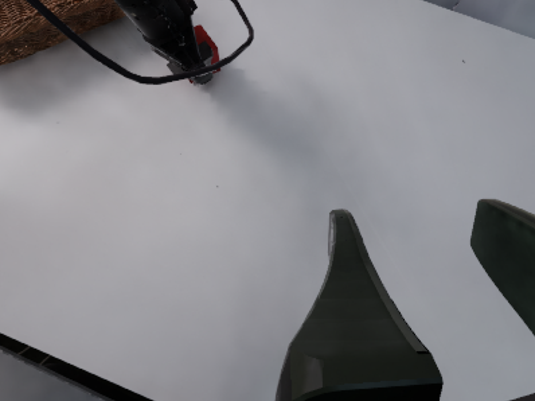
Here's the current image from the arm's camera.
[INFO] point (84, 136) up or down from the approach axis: Down
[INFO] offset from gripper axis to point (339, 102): Right: 5.2 centimetres, then down: 5.1 centimetres
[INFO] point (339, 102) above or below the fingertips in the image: Above
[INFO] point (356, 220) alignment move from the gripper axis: Right: 5.6 centimetres, then down: 17.0 centimetres
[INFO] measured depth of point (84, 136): 43.2 centimetres
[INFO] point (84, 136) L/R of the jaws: Left
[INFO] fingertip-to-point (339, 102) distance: 39.0 centimetres
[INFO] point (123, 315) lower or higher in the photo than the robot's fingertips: Lower
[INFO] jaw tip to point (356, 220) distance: 30.9 centimetres
